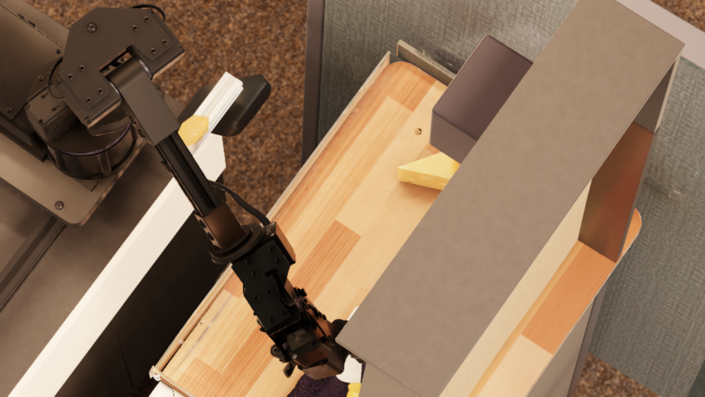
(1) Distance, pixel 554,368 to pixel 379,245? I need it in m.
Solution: 0.27 m
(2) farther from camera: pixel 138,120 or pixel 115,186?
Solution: pixel 115,186
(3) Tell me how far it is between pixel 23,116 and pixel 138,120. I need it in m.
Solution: 0.34 m
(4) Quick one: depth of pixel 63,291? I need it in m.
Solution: 2.63 m
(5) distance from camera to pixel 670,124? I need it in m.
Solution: 2.51 m
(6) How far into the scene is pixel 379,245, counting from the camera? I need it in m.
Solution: 2.60 m
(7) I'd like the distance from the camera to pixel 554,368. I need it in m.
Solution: 2.75 m
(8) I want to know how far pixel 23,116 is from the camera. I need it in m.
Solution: 2.57 m
